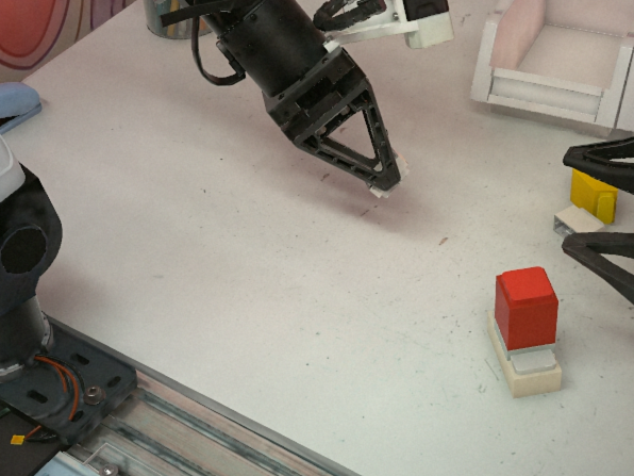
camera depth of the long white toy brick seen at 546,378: 78.5 cm
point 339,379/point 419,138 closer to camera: point 339,379
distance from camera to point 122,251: 93.0 cm
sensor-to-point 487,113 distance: 103.0 cm
